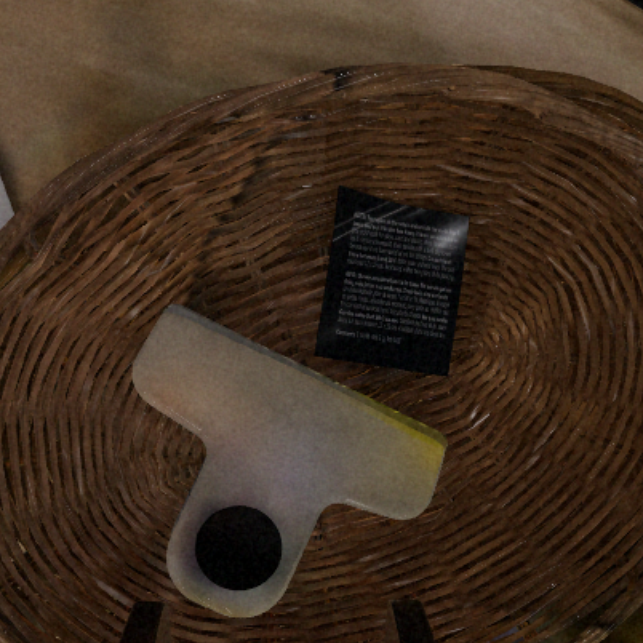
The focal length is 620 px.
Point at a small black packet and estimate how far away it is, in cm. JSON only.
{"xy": [384, 272], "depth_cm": 17.2}
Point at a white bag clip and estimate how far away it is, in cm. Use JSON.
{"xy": [271, 402], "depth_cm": 15.8}
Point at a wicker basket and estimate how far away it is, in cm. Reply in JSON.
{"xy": [477, 327], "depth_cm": 18.4}
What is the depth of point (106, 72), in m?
0.18
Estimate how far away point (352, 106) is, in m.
0.14
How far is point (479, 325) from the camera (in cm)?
18.4
